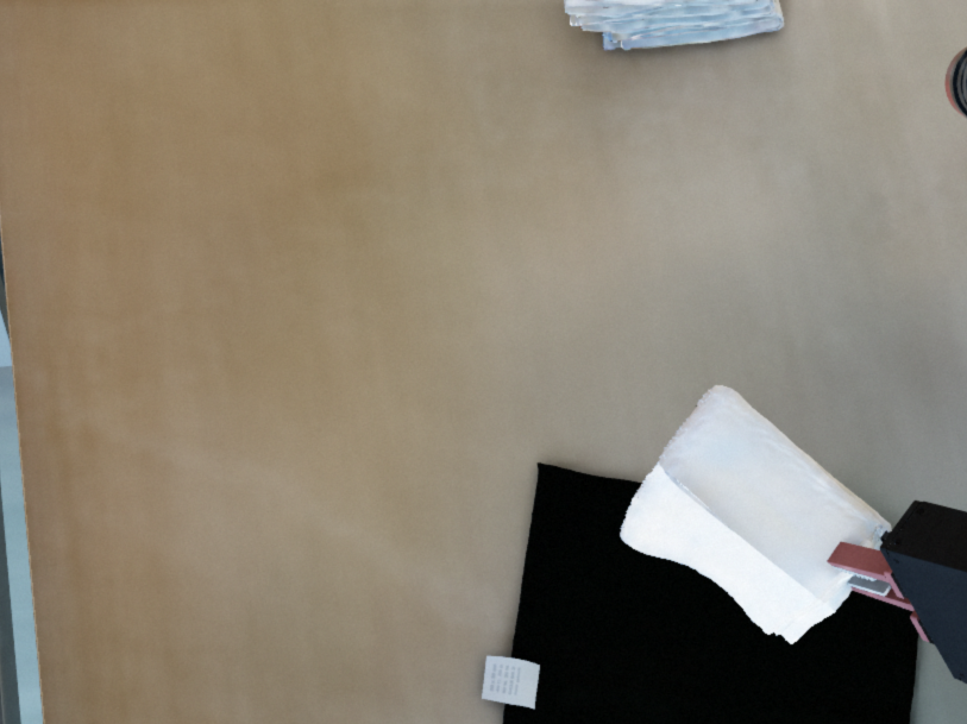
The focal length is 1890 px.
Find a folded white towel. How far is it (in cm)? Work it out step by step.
Location: (755, 493)
Endpoints: (661, 454), (847, 580)
Span in pixels = √((847 − 661)² + (580 − 454)²) = 225 px
Physical span ≈ 15.5 cm
Depth = focal length × physical span ÷ span in pixels = 1890 × 15.5 ÷ 225 = 130.2 cm
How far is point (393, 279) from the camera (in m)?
1.533
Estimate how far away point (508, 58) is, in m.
1.619
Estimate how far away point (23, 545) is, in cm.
215.0
